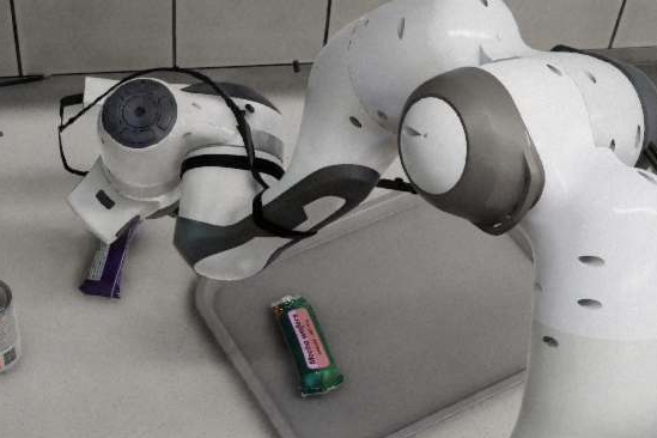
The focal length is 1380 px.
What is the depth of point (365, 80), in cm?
108.1
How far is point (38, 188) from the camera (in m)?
1.698
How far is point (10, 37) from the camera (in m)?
1.765
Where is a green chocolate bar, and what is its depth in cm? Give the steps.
Pixel: (287, 308)
Edges: (289, 351), (324, 336)
Span in pixels = sqrt((324 - 289)**2 + (351 - 336)**2) = 38 px
Physical span ~ 4.3 cm
Depth = focal length * physical span / span in pixels = 1380 * 4.3 / 38 = 156.2 cm
